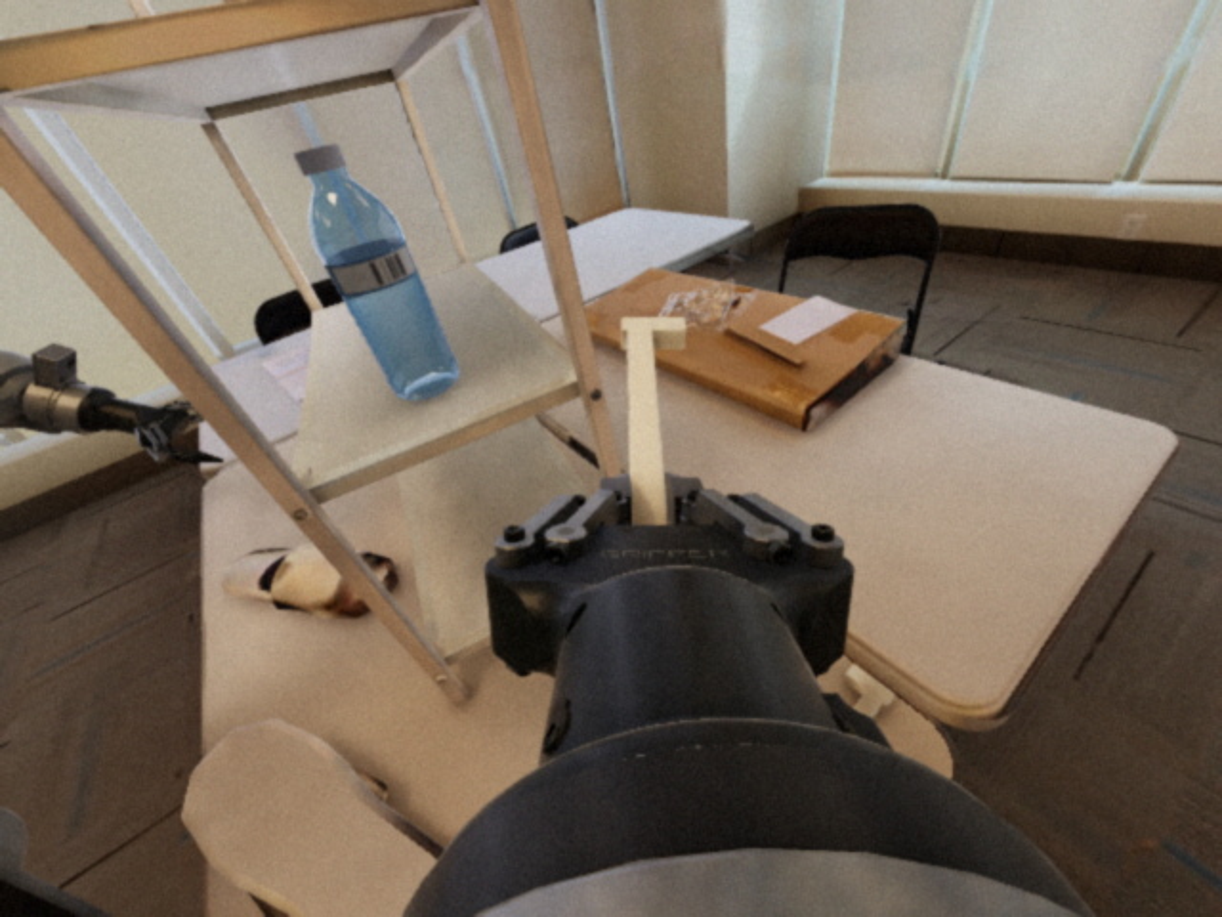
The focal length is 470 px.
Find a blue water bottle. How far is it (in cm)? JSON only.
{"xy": [365, 243], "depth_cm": 34.0}
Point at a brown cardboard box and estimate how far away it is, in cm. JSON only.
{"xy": [758, 373], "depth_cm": 86.5}
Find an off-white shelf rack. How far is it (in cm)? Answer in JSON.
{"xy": [466, 430], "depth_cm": 38.2}
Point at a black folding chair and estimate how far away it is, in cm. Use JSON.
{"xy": [823, 228], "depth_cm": 154.4}
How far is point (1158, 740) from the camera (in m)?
1.00
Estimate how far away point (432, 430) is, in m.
0.38
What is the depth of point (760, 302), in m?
1.04
